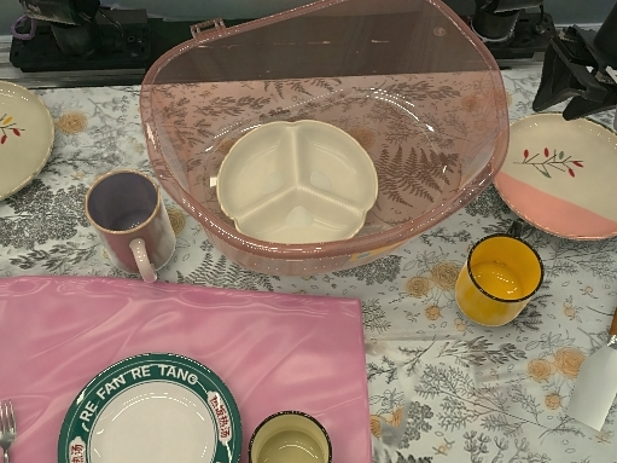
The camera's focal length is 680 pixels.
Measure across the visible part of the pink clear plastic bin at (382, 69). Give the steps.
Real span: about 42.1 cm
Opposite edges: (158, 180), (502, 79)
Apparent span = sqrt((502 - 158)^2 + (180 - 79)^2) = 359 px
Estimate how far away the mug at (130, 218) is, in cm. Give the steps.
Real span: about 13.1 cm
Opposite edges: (108, 172), (156, 270)
Apparent span = sqrt((156 - 108)^2 + (270 - 172)^2) = 109 px
Depth = focal length * real span / apparent span = 680 * 13.1 / 109 = 81.7 cm
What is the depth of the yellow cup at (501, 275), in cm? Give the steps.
Real span: about 11.3 cm
Opposite edges: (456, 301), (539, 255)
Apparent span = sqrt((539 - 456)^2 + (301 - 255)^2) = 95 px
Depth = focal length * real span / apparent span = 680 * 11.3 / 95 = 80.9 cm
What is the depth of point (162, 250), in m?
0.839
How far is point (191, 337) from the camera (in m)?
0.832
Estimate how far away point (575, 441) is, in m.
0.789
